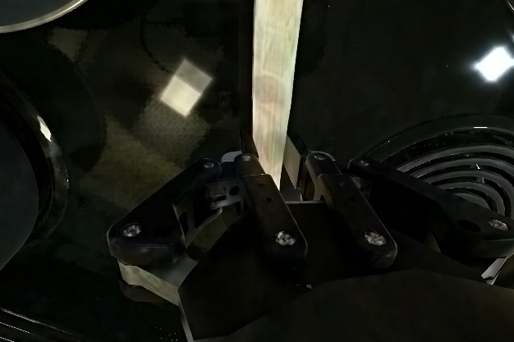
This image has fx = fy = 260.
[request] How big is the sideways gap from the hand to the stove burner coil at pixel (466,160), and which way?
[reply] Right 0.176 metres
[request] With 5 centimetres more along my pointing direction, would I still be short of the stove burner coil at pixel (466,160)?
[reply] No
